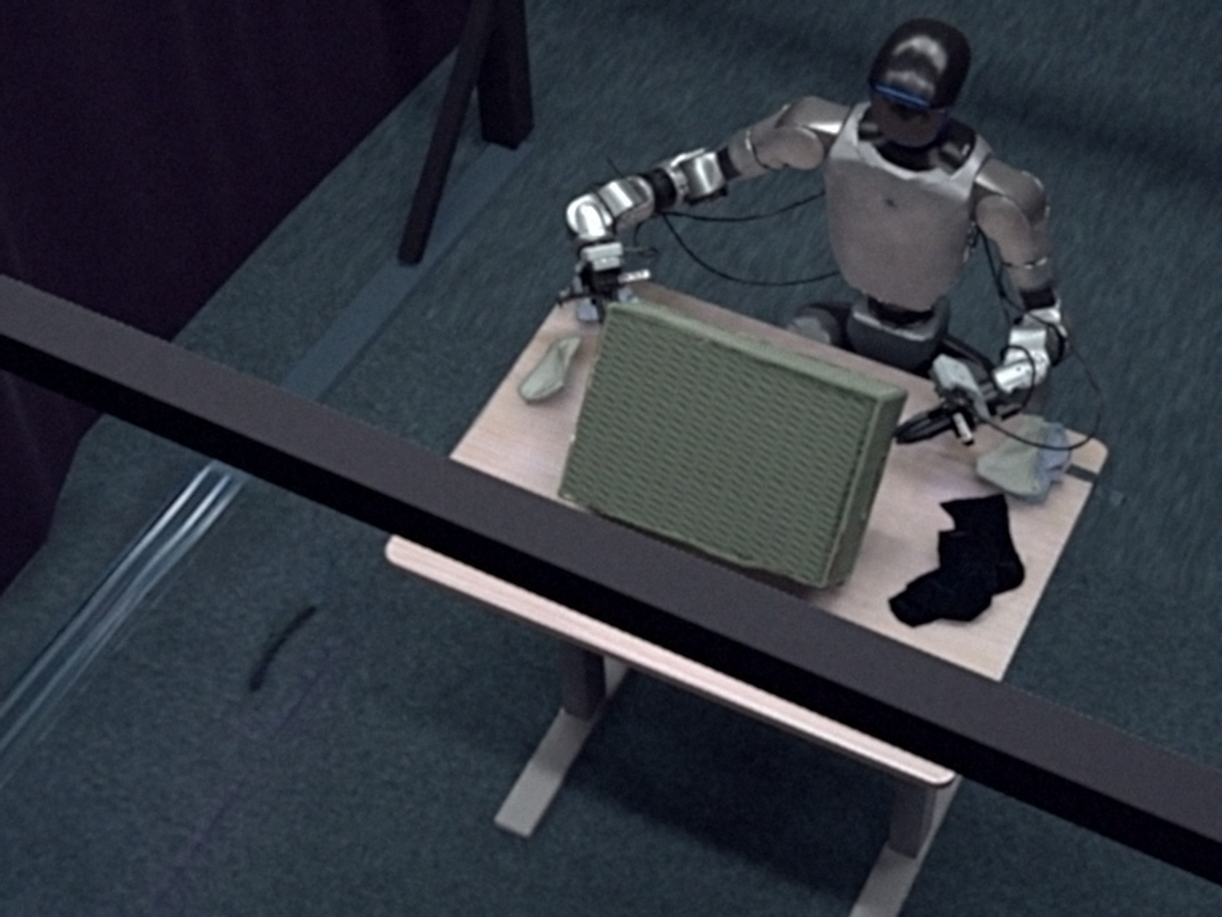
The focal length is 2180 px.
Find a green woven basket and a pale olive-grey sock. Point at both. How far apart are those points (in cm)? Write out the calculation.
Green woven basket: at (727, 403), depth ≈ 272.5 cm
Pale olive-grey sock: at (1011, 475), depth ≈ 289.3 cm
Gap in the image plane ≈ 39.6 cm
Depth gap = 289.3 − 272.5 = 16.8 cm
Distance = √(gap in the image plane² + depth gap²) = √(39.6² + 16.8²) = 43.0 cm
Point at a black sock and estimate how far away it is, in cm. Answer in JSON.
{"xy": [942, 585], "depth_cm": 278.4}
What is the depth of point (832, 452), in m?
2.681
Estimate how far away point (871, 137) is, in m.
2.824
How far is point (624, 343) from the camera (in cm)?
277.0
